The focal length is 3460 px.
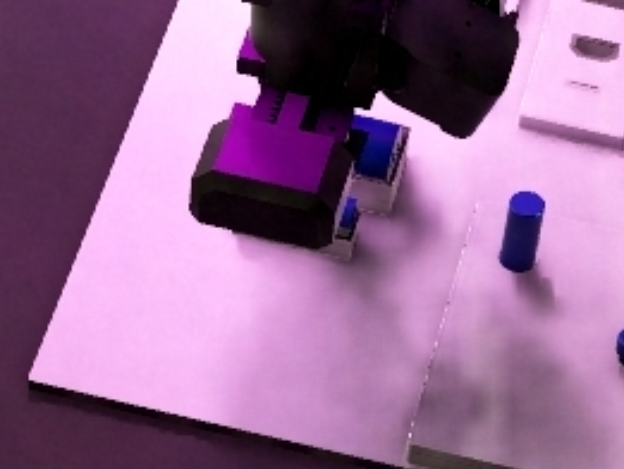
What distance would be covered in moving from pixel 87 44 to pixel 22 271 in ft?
0.490

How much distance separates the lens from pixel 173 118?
1.602 meters

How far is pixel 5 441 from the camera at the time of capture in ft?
4.828

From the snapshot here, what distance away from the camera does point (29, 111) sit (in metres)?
1.607

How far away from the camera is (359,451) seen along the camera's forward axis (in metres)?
1.474

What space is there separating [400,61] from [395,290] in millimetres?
141

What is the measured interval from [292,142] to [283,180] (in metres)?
0.023

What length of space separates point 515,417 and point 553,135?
18.7 cm

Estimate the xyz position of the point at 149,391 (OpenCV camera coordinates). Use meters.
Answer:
(-0.070, 0.067, 1.488)

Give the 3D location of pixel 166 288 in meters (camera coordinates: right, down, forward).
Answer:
(-0.064, 0.024, 1.530)

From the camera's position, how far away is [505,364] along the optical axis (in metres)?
1.496

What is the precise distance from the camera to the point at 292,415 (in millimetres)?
1485

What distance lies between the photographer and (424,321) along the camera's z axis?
1528 millimetres

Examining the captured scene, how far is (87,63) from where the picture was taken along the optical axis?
163.2 cm

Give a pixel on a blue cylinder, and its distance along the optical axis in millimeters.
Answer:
(522, 230), 1515 millimeters
